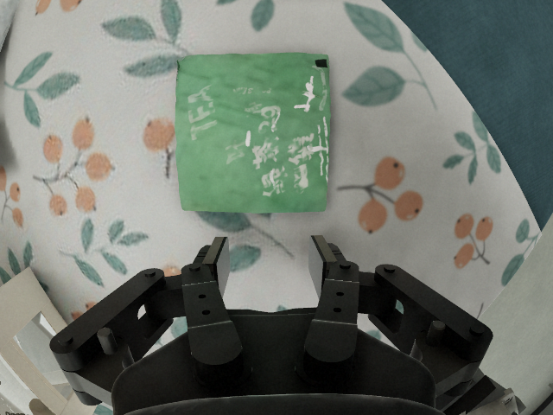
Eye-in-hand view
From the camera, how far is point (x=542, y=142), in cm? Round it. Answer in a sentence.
Point (x=542, y=142) appears at a camera distance of 17 centimeters.

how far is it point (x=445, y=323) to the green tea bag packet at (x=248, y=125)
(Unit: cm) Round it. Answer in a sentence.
The distance from point (x=445, y=323) to the green tea bag packet at (x=248, y=125) is 14 centimeters.

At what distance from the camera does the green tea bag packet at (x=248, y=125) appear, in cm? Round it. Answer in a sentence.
The picture puts the green tea bag packet at (x=248, y=125) at a depth of 16 centimeters.

